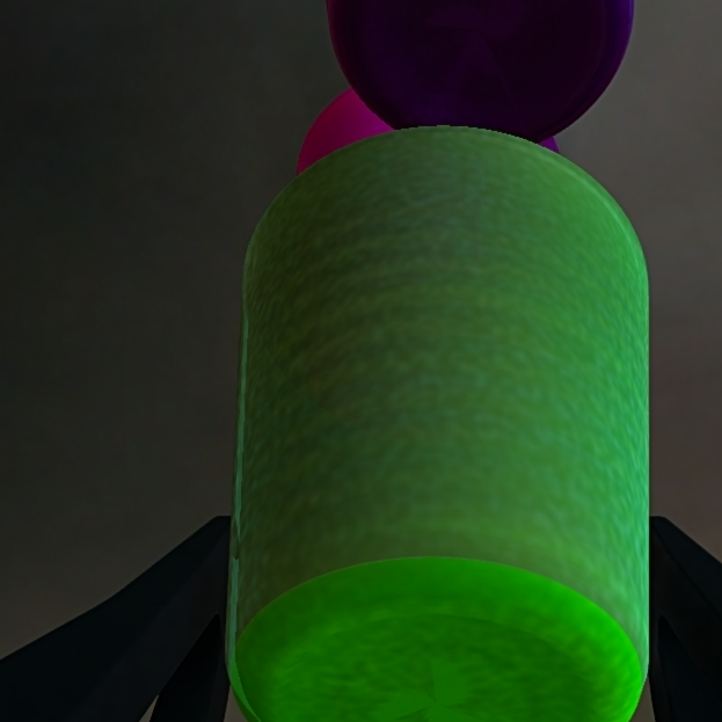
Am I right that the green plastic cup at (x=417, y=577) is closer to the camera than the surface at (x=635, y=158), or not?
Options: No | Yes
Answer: Yes
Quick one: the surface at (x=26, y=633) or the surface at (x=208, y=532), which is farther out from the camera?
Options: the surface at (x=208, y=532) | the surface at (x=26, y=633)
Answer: the surface at (x=26, y=633)
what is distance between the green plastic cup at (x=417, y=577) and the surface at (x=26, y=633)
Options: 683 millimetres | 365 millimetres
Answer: 365 millimetres
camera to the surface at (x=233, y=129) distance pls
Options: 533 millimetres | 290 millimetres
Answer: 290 millimetres
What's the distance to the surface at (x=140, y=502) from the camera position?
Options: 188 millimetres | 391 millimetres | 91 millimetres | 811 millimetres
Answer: 391 millimetres
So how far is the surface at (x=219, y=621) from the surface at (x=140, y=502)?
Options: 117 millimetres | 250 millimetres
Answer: 250 millimetres
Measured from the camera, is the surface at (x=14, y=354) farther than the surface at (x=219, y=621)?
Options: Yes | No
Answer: Yes
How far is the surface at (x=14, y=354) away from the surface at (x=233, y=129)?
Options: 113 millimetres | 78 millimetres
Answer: 113 millimetres
